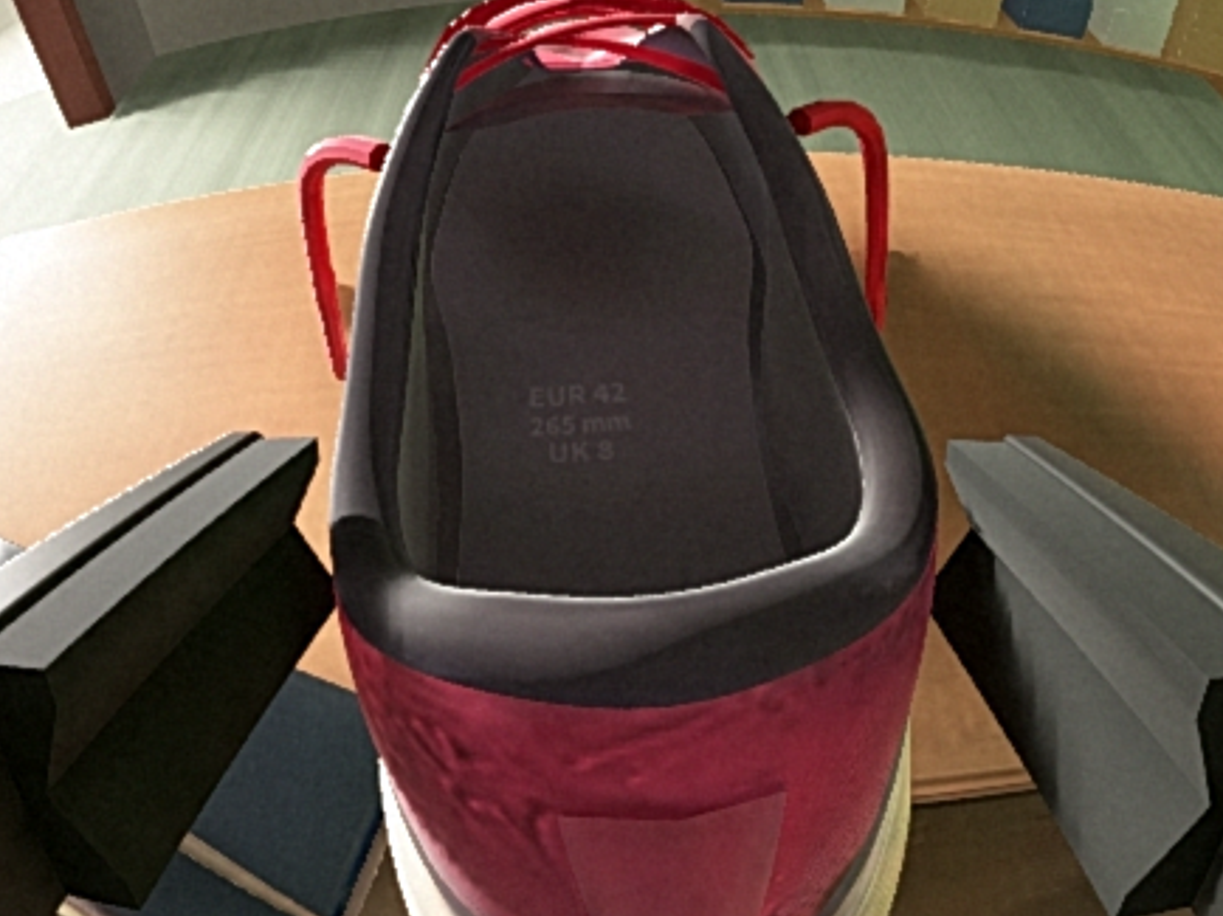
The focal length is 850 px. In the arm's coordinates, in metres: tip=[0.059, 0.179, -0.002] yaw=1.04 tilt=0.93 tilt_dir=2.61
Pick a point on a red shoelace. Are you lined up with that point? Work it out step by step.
Red shoelace: at (314, 184)
Spot straight below the gripper: (636, 648)
Gap right in the image: about -0.061 m
Gap up in the image: about 0.070 m
Image right, in the arm's axes = (cos(yaw), sin(yaw)) = (cos(1.04), sin(1.04)) = (0.506, 0.862)
Image up, in the arm's axes = (-sin(yaw), cos(yaw)) = (-0.862, 0.506)
Move = gap right * image right + gap up * image up = -0.061 * (0.506, 0.862) + 0.070 * (-0.862, 0.506) = (-0.091, -0.017) m
Goal = tip + move = (0.059, 0.179) + (-0.091, -0.017) = (-0.032, 0.162) m
Length of the move = sqrt((-0.091)^2 + (-0.017)^2) = 0.093 m
Lined up (within 0.02 m)? 0.093 >= 0.02, so no
